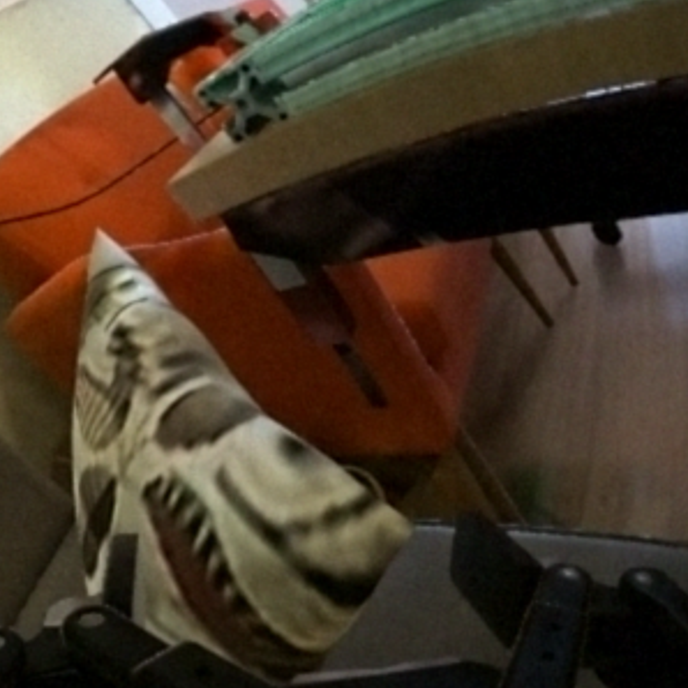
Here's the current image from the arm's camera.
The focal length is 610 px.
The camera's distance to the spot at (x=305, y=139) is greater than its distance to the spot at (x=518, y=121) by 41 mm.
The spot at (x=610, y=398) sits 1082 mm from the camera.
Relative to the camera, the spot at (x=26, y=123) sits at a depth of 1146 mm.
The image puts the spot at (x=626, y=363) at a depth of 1127 mm.
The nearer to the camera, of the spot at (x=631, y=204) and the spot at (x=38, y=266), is the spot at (x=631, y=204).
